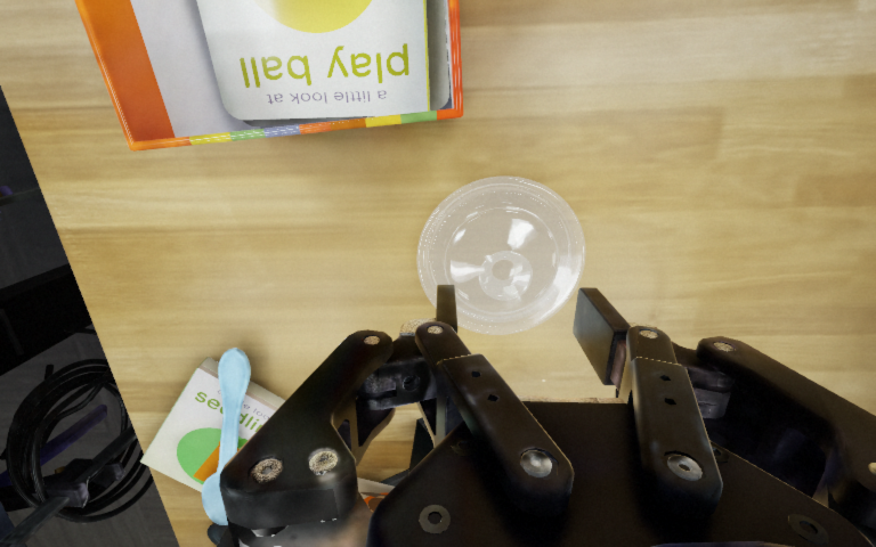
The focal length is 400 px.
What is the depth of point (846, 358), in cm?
25.5
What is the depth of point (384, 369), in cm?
11.6
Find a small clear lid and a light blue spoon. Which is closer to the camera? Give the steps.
Small clear lid: pixel (514, 286), depth ≈ 20.6 cm
Light blue spoon: pixel (232, 393), depth ≈ 25.9 cm
Compare the depths: 20.6 < 25.9
Answer: small clear lid
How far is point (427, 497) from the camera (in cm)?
7.1
